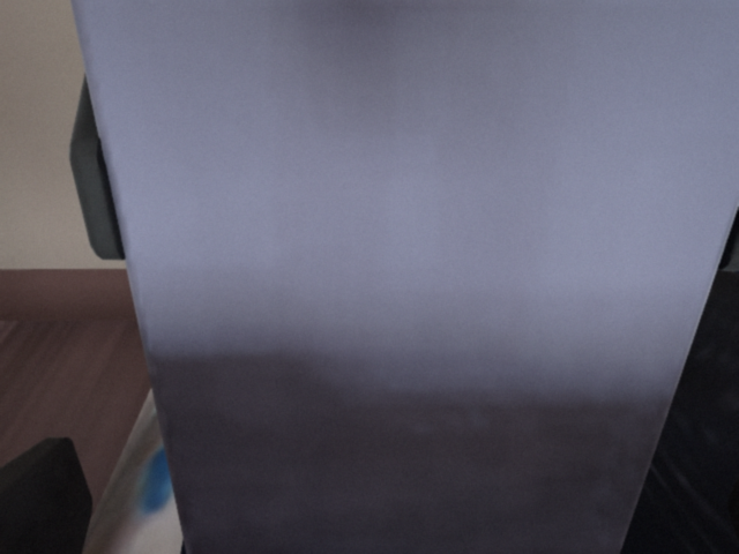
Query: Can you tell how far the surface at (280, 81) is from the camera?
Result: It's 64 mm away.
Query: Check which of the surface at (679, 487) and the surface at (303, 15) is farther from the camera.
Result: The farther one is the surface at (679, 487).
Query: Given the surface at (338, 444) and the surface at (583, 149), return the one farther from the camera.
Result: The more distant is the surface at (338, 444).
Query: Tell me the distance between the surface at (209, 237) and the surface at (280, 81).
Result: About 20 mm apart.
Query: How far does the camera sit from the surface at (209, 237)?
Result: The depth is 73 mm.
